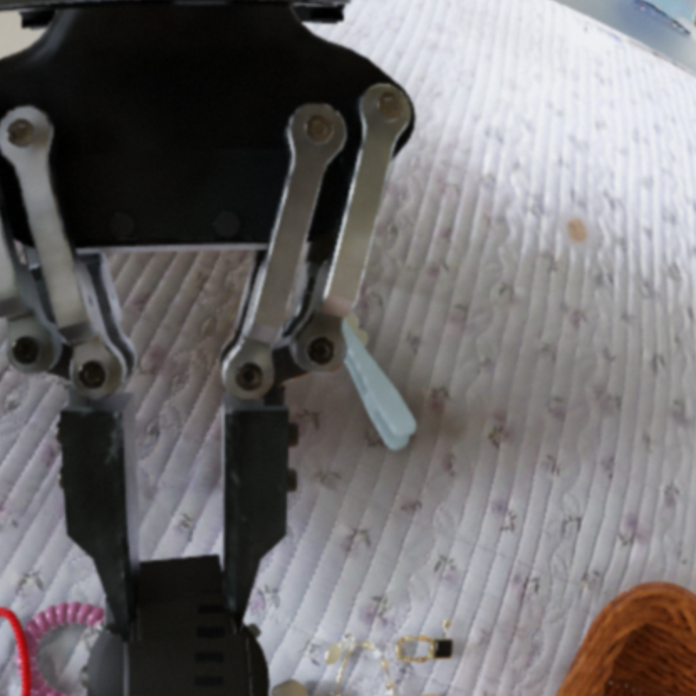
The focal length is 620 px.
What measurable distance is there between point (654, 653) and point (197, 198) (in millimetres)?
285

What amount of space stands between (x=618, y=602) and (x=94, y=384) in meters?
0.23

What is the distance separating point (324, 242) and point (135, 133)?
5.0 centimetres

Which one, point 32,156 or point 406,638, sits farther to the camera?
point 406,638

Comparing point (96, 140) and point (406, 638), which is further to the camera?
point (406, 638)

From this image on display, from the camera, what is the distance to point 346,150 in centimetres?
11.1

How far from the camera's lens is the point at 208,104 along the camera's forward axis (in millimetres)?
104

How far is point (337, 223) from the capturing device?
110 millimetres

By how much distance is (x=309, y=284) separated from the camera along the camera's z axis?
0.13 meters

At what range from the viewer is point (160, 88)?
0.10 m

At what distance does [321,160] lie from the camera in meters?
0.10

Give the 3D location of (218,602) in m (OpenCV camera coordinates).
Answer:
(-0.026, 0.055, 0.123)

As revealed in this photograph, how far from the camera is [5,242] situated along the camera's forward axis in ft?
0.31

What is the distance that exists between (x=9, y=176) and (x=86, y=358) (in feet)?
0.12

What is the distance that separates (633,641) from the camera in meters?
0.25

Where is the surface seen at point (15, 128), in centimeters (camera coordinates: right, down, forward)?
(-5.5, -3.8, 9.0)

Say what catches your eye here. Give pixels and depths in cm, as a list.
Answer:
- black wristwatch (181,670): 10.7 cm
- orange wicker basket (658,651): 25.0 cm
- purple coil hair tie (81,611): 23.1 cm

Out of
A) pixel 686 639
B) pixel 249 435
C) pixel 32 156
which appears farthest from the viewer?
pixel 686 639
